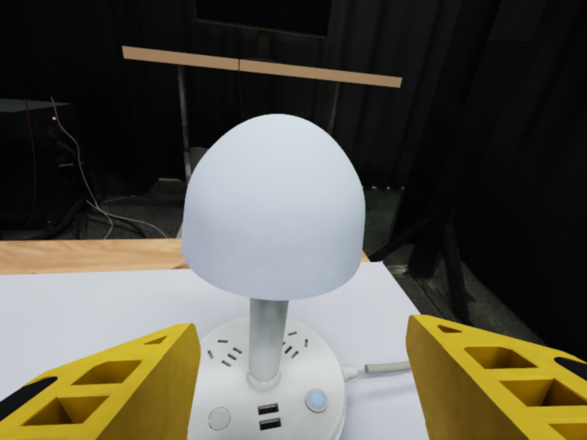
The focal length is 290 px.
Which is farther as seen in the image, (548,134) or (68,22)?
(68,22)

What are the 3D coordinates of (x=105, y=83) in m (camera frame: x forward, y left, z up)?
(1.490, 0.968, 0.704)

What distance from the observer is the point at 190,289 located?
309 millimetres

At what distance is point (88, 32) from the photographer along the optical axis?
4.546 feet

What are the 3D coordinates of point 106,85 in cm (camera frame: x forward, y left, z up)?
(149.6, 96.7, 69.4)

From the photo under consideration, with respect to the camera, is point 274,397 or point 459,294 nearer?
point 274,397

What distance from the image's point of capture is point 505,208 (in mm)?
1247

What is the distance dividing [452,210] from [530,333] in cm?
55.5

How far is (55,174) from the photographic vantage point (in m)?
1.363

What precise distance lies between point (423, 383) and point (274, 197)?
71mm

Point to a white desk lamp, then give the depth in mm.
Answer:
(277, 191), 100 mm

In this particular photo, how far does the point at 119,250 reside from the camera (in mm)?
386

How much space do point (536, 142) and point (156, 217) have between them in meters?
1.796

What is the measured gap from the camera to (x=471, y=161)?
1049 mm

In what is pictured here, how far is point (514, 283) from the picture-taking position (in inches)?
47.01

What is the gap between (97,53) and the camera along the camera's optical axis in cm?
142.7

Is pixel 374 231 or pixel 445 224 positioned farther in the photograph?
pixel 374 231

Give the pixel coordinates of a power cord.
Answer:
(400, 365)

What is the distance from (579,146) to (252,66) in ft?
3.632
